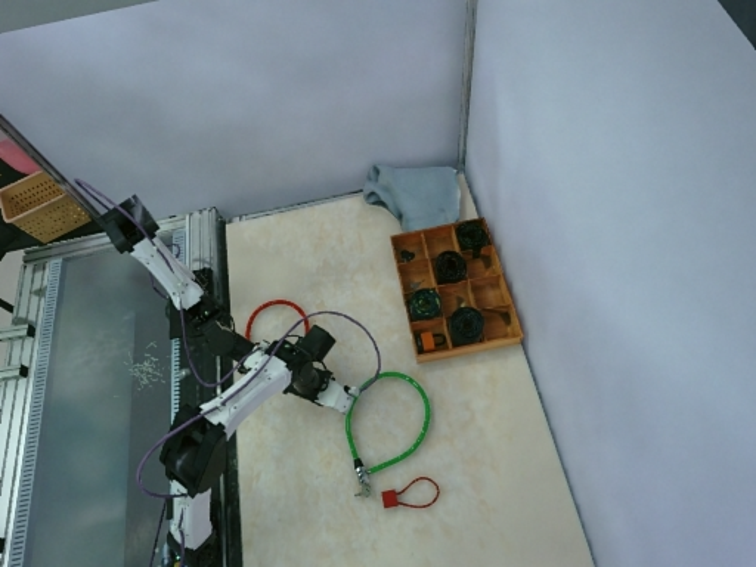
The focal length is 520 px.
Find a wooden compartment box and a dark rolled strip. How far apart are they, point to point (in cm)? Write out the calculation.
Wooden compartment box: at (504, 321), depth: about 129.0 cm
Dark rolled strip: at (467, 231), depth: about 136.2 cm
Offset across the image: about 24.6 cm
Depth offset = 136.2 - 129.0 = 7.2 cm
Straight-line distance = sqrt(offset across the image^2 + depth offset^2) = sqrt(24.6^2 + 7.2^2) = 25.6 cm
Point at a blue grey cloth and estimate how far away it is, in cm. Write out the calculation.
Location: (411, 189)
Edges: (363, 197), (458, 201)
Apparent size = sqrt((458 - 363)^2 + (201 - 197)^2) = 95 px
True size: about 27.2 cm
Depth = focal length * true size / apparent size = 520 * 27.2 / 95 = 148.9 cm
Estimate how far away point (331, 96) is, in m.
1.274
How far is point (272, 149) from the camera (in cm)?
139.5
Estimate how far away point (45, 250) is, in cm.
155.7
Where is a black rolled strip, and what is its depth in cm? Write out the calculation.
Location: (468, 318)
Edges: (466, 307), (466, 345)
Apparent size = 345 - 307 = 38 px
True size: about 9.3 cm
Depth = focal length * true size / apparent size = 520 * 9.3 / 38 = 127.3 cm
